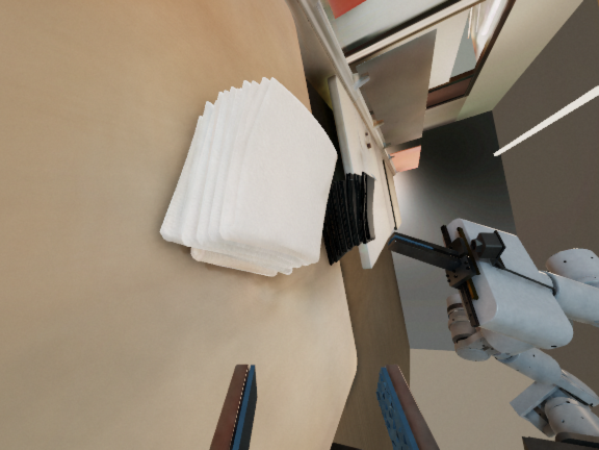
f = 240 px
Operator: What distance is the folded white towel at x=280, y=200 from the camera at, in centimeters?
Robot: about 21.5 cm
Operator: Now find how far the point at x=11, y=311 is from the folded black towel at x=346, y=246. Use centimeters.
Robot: about 45.8 cm
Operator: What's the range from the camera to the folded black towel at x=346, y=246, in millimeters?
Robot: about 505 mm
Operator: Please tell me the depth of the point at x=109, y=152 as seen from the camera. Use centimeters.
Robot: about 16.9 cm
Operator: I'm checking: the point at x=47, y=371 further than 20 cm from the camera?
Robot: no
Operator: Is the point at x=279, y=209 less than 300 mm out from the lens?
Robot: yes
